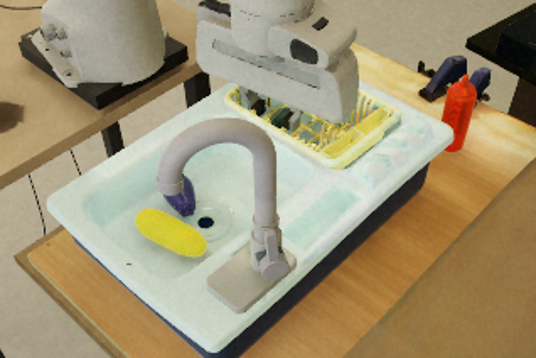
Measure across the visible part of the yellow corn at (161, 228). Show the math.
Real size ~ 8.6 cm
Endpoints: (136, 215), (205, 250)
Apparent size = sqrt((205 - 136)**2 + (250 - 215)**2) = 77 px
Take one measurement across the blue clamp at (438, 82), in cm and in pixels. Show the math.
Real size ~ 7.8 cm
Endpoints: (424, 97), (465, 57)
Apparent size = sqrt((465 - 424)**2 + (97 - 57)**2) = 57 px
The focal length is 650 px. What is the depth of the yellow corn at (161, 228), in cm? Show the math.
Distance = focal length * real size / apparent size = 650 * 8.6 / 77 = 72.6 cm
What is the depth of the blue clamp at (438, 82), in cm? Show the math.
Distance = focal length * real size / apparent size = 650 * 7.8 / 57 = 88.9 cm
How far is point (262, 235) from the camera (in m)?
0.56
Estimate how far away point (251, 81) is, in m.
0.74
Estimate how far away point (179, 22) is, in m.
1.10
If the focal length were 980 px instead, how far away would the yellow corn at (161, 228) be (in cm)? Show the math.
Distance = focal length * real size / apparent size = 980 * 8.6 / 77 = 109.5 cm
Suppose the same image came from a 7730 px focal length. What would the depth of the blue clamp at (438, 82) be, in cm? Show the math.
Distance = focal length * real size / apparent size = 7730 * 7.8 / 57 = 1057.8 cm
